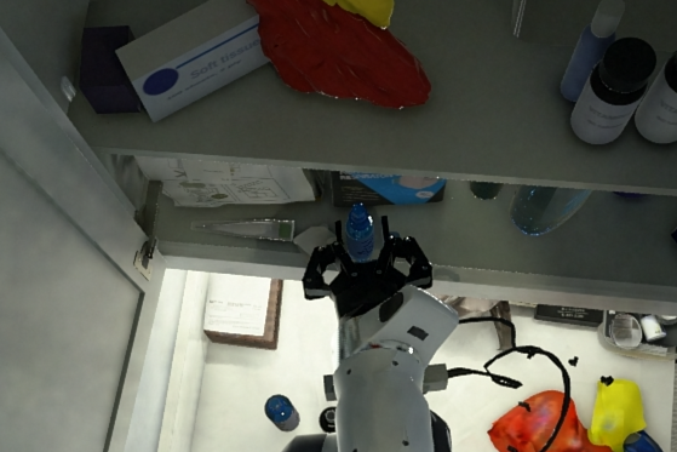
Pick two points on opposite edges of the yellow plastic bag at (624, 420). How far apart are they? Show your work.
Real size ≈ 8.8 cm
Edge pixels: (593, 414), (645, 424)
Size in pixels = √((645 - 593)² + (424 - 414)²) = 53 px
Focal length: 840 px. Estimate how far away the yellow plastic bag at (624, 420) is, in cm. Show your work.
Distance from the camera = focal length × real size / size in pixels = 840 × 8.8 / 53 = 139.5 cm
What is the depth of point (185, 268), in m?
1.084
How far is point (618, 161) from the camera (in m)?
0.734
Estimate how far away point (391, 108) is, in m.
0.772
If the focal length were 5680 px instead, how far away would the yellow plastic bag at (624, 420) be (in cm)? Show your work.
Distance from the camera = focal length × real size / size in pixels = 5680 × 8.8 / 53 = 943.1 cm
